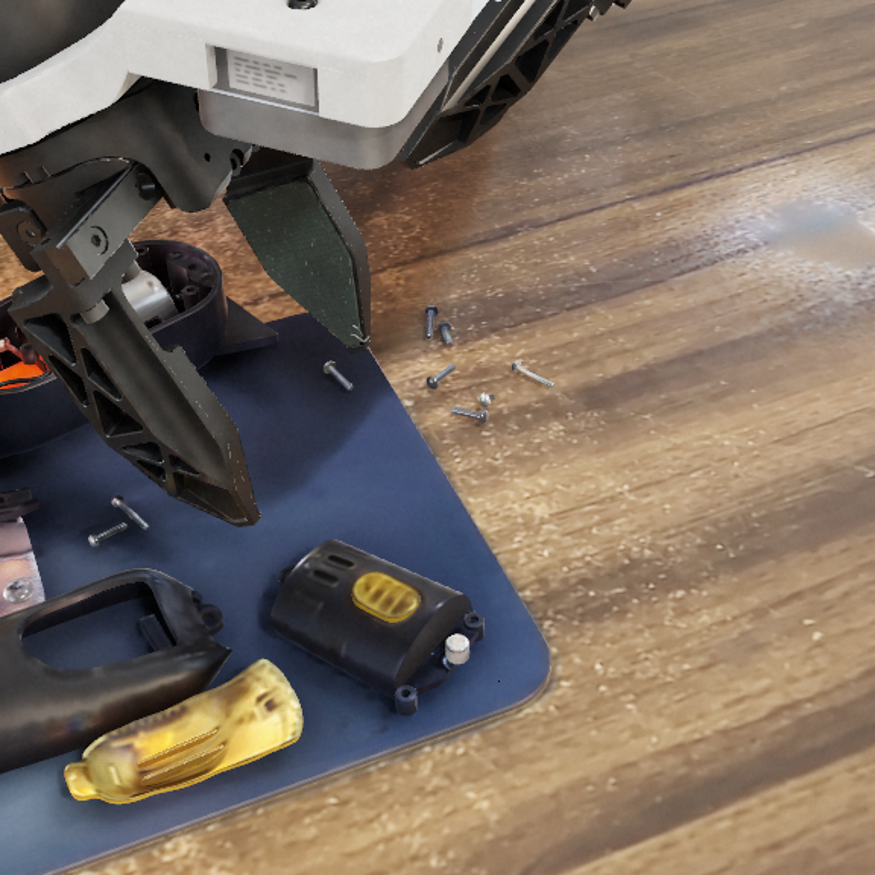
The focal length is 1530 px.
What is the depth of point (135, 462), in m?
0.346
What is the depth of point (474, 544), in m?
0.440
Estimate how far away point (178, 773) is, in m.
0.382
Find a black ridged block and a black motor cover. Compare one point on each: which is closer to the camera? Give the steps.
Black ridged block: pixel (15, 503), depth ≈ 44.2 cm
Black motor cover: pixel (418, 629), depth ≈ 39.1 cm
Depths: 39.1 < 44.2
Answer: black motor cover
